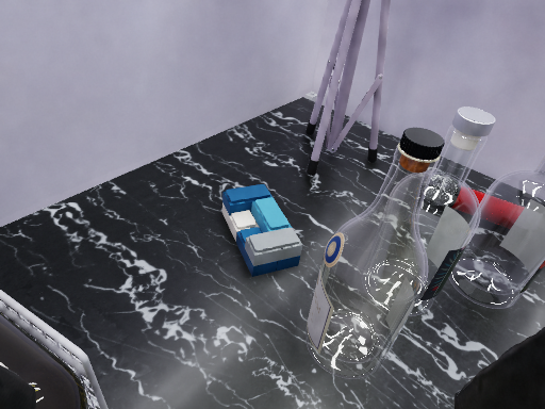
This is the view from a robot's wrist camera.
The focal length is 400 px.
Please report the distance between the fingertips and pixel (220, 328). About 0.365 m from pixel (220, 328).
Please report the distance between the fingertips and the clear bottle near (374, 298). About 0.254 m from the clear bottle near (374, 298).
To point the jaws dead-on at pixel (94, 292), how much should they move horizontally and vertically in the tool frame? To center pixel (94, 292) on the tool axis, the gripper moves 0.195 m left and 0.076 m down.
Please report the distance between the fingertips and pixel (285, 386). About 0.338 m from pixel (285, 386).
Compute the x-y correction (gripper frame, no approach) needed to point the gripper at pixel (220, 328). The gripper should go 0.049 m left and 0.111 m down.
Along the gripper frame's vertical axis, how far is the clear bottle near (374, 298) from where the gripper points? Go 0.048 m down.
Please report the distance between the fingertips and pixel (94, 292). About 0.420 m from pixel (94, 292).
